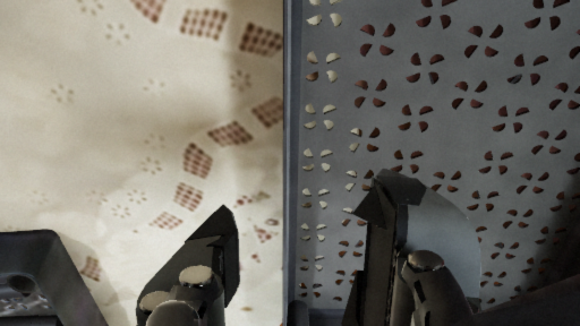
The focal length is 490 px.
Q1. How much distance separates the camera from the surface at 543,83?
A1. About 21.7 cm.

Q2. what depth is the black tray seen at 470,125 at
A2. About 23.0 cm.

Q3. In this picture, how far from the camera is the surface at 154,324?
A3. About 8.8 cm.

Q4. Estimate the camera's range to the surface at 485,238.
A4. About 27.7 cm.

